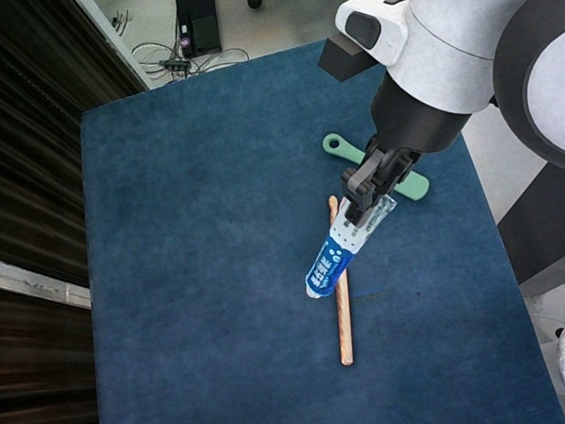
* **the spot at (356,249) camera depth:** 548 millimeters
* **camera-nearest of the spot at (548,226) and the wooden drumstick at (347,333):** the wooden drumstick at (347,333)
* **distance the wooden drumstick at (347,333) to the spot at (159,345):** 273 millimeters
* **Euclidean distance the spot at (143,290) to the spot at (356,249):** 388 millimeters
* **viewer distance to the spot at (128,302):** 793 millimeters
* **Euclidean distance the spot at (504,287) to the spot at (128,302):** 540 millimeters
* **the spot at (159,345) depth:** 765 millimeters
